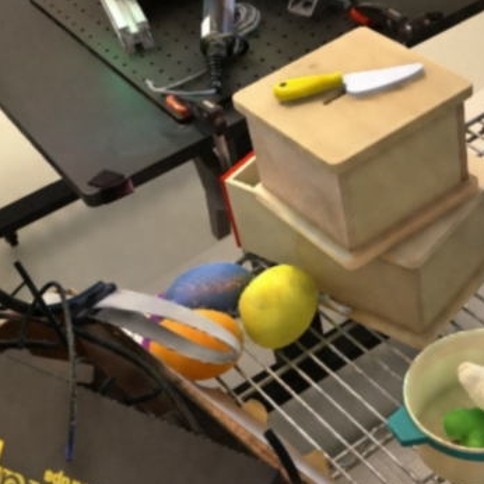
Prompt: Compute the depth of the black cables near (74, 309) in camera coordinates. Give it in m. Digits only.
Response: 0.675

Prompt: what depth is the wooden box near (308, 164) at
Give it in m. Digits only.
Response: 0.837

Prompt: In terms of depth, which comes first from the camera: the toy knife or the white strap near (133, 305)?
Response: white strap

Prompt: Actual length of the white strap near (133, 305), please. Give it in m. Digits only.
Response: 0.100

Prompt: How far does the camera sit from the dark handheld cylinder near (216, 18) (m)? Digits only.
Response: 1.261

